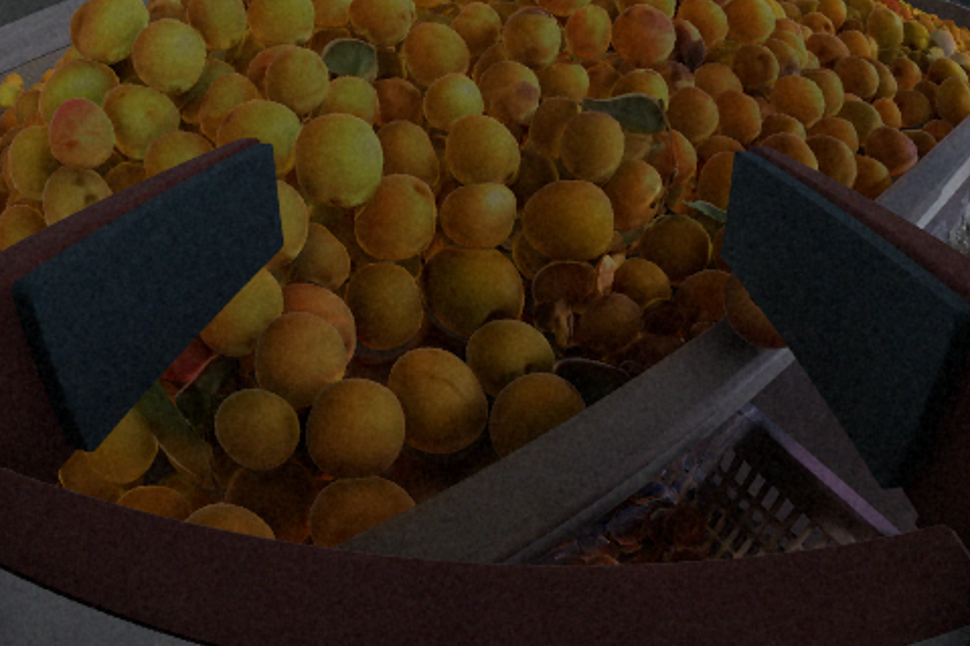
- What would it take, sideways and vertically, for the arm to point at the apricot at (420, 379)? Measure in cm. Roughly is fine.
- 3 cm left, 9 cm down
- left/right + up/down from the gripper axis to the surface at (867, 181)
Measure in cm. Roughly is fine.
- 21 cm right, 4 cm down
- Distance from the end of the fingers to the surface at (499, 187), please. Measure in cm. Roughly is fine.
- 14 cm
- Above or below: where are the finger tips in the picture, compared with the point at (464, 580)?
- above
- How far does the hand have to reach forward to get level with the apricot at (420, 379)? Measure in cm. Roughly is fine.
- 6 cm
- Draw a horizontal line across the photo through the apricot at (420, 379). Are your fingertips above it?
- yes
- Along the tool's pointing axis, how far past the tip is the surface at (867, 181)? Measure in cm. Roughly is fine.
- 20 cm
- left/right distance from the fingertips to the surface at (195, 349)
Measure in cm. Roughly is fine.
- 11 cm left
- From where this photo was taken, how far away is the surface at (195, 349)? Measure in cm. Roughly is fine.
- 20 cm
